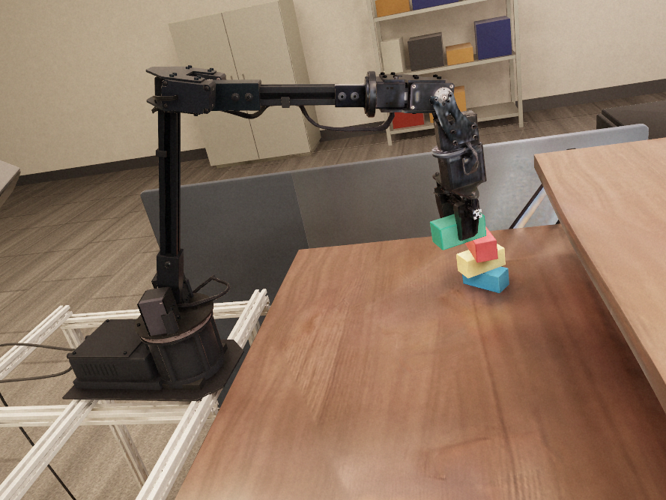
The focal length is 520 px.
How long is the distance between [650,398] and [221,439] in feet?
1.454

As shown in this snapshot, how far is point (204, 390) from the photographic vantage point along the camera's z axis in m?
0.668

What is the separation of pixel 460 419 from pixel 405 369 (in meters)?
0.101

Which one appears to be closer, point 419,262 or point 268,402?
point 268,402

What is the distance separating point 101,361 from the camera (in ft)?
2.248

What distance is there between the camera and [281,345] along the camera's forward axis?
2.337ft

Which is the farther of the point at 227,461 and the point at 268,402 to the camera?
the point at 268,402

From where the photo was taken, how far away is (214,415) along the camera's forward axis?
675mm

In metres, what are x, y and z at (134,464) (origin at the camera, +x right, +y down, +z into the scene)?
(-0.422, 0.456, 1.126)

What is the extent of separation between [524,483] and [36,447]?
0.555 metres

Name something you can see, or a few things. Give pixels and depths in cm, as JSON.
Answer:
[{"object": "blue block", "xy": [490, 280], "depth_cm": 72.2}]

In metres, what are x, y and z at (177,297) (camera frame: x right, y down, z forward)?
(-0.196, 0.060, 0.659)

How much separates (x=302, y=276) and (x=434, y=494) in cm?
47.2

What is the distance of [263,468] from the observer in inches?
20.87

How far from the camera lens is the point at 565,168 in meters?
0.745

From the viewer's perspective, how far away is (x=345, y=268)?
2.871 ft

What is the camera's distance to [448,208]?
63.9 centimetres

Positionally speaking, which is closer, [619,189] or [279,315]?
[619,189]
